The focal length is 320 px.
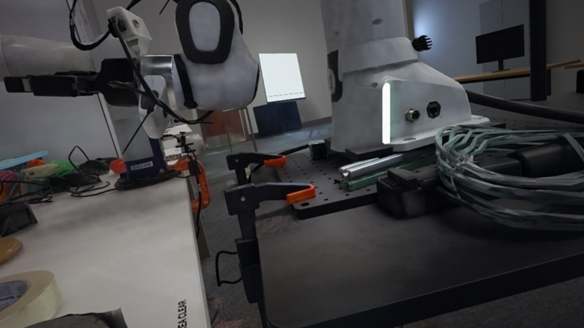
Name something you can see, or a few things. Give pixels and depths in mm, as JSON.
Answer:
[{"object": "black faceted block", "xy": [7, 219], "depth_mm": 553}]

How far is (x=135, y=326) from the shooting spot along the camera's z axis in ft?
0.804

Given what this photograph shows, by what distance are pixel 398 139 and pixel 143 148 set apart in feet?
1.968

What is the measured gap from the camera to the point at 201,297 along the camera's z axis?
0.878ft

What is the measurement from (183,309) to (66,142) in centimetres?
151.1

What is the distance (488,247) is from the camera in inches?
9.63

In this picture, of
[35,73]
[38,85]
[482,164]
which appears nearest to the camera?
[482,164]

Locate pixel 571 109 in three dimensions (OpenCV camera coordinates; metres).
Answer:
(0.568, -0.111, 0.656)

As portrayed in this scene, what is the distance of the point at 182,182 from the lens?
2.394ft

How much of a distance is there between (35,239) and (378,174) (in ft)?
1.750

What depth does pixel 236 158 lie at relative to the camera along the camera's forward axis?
584mm

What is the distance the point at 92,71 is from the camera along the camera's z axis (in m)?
0.500

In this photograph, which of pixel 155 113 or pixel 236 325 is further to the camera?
pixel 236 325

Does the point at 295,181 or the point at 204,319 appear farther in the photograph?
the point at 295,181

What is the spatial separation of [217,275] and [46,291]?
346 millimetres

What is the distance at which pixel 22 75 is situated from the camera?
66.7 centimetres

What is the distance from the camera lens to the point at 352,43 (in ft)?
1.369

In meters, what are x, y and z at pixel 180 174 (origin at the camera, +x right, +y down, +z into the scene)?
(-0.284, 0.025, 0.817)
